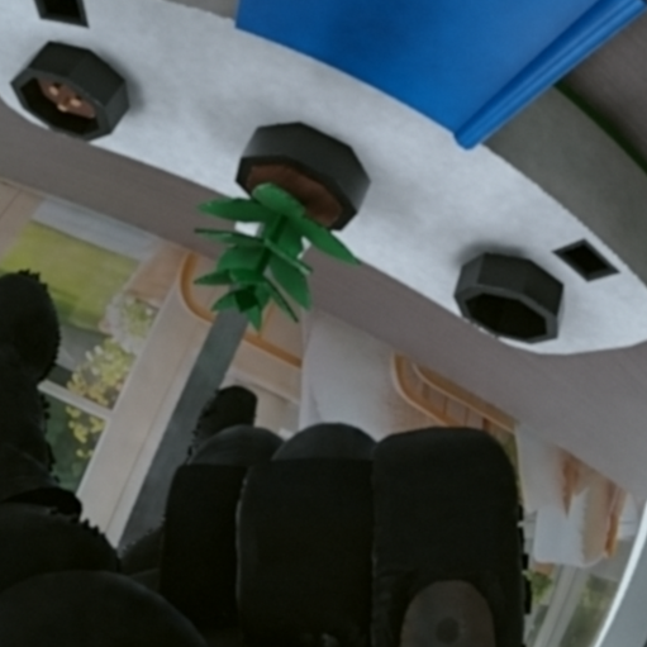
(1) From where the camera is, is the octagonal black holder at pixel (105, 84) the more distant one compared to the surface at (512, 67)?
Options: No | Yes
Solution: Yes
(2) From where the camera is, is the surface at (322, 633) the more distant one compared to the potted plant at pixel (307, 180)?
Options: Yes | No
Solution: No
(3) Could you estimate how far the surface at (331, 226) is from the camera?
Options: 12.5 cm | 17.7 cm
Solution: 17.7 cm
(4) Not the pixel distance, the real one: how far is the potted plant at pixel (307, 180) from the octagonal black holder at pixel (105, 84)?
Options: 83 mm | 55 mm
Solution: 83 mm
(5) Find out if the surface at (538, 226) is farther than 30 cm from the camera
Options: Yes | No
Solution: No
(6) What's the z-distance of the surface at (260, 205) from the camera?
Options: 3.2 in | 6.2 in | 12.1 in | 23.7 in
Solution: 6.2 in
